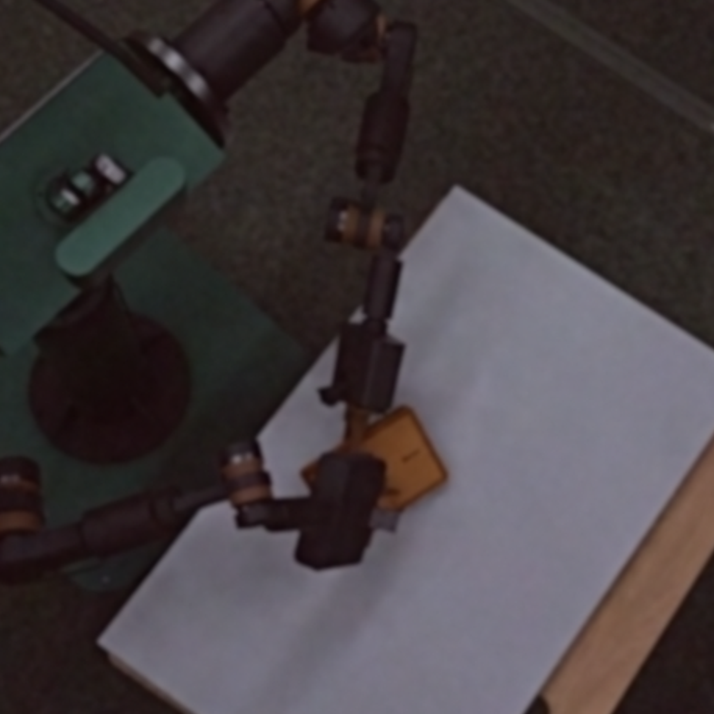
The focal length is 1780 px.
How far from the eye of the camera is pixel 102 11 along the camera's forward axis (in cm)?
334.9

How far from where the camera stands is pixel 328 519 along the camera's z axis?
2.18 meters

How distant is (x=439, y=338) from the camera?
2.47m

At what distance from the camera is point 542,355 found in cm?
245.7

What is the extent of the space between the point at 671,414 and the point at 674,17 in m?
1.15

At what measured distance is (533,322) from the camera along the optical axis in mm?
2474

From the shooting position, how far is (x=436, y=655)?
2.33m

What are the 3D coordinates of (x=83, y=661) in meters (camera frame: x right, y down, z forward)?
(-0.437, 0.490, 2.946)

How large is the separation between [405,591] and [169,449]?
1.972ft

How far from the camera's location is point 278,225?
319.2cm

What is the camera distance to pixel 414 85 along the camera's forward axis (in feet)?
10.75

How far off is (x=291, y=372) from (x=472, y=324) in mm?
460

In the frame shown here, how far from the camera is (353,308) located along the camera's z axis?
3134mm

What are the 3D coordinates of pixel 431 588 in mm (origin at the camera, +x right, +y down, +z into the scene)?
(99, 304, 2355)

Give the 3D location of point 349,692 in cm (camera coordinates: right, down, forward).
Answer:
(-0.9, 43.1, 231.4)
